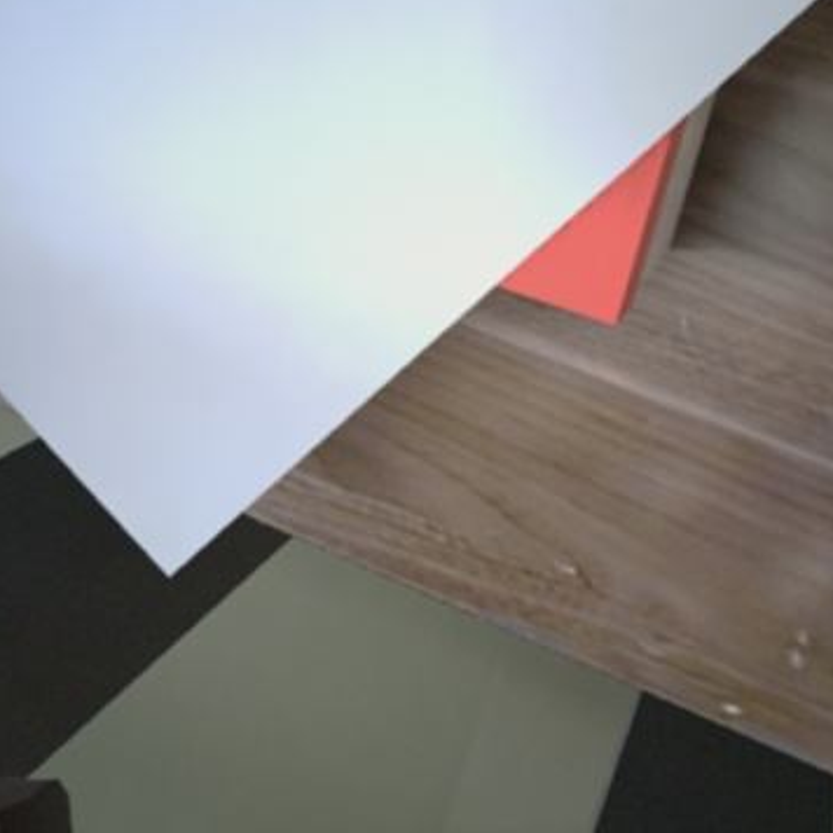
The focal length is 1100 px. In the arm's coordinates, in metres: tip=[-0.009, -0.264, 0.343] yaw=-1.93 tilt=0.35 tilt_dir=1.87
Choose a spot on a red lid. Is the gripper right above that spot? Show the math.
Red lid: pixel (569, 267)
Spot straight below the gripper: (791, 232)
Offset right in the picture ~ -0.049 m
Offset up in the picture ~ 0.004 m
Picture right, in the arm's axes = (cos(yaw), sin(yaw)) = (cos(-1.93), sin(-1.93)) = (-0.352, -0.936)
Picture up, in the arm's axes = (-sin(yaw), cos(yaw)) = (0.936, -0.352)
Move = offset right * picture right + offset up * picture up = -0.049 * (-0.352, -0.936) + 0.004 * (0.936, -0.352) = (0.021, 0.044) m
Goal = tip + move = (-0.009, -0.264) + (0.021, 0.044) = (0.012, -0.220) m
Length of the move = sqrt(0.021**2 + 0.044**2) = 0.049 m
Lined up (within 0.02 m)? 0.049 >= 0.02, so no
